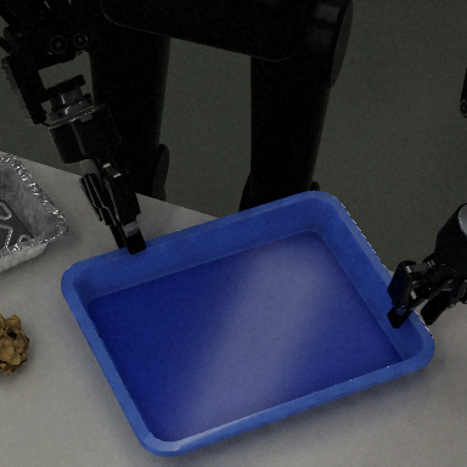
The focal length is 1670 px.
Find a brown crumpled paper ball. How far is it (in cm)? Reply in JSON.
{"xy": [10, 339], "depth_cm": 187.3}
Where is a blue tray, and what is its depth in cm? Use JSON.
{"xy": [161, 347], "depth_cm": 193.4}
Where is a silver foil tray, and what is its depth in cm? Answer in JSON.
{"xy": [0, 203], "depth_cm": 206.9}
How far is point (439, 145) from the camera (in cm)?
327.2
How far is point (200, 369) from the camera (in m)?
1.917
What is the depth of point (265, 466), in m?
1.838
